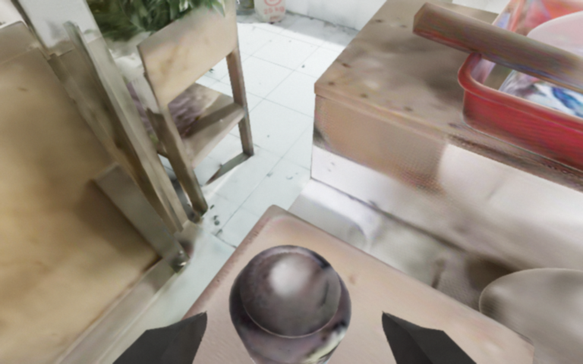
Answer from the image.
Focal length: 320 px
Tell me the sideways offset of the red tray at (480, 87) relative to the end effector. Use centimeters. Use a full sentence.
Measured left/right from the fingertips, the red tray at (480, 87) sits 15.4 cm right.
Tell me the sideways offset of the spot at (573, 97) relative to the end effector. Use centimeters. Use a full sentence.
Measured left/right from the fingertips, the spot at (573, 97) sits 28.0 cm right.
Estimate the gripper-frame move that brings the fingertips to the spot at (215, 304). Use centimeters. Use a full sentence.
The gripper should go 4.8 cm left, 1.7 cm down and 5.2 cm forward.
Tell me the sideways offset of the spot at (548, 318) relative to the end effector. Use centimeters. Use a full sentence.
Measured left/right from the fingertips, the spot at (548, 318) sits 22.3 cm right.
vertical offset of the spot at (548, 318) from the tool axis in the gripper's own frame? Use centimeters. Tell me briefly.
You'd move 5.9 cm down.
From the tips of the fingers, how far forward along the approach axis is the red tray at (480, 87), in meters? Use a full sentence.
The approach-axis offset between the TCP and the red tray at (480, 87) is 0.117 m.
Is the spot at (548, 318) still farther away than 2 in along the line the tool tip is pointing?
Yes
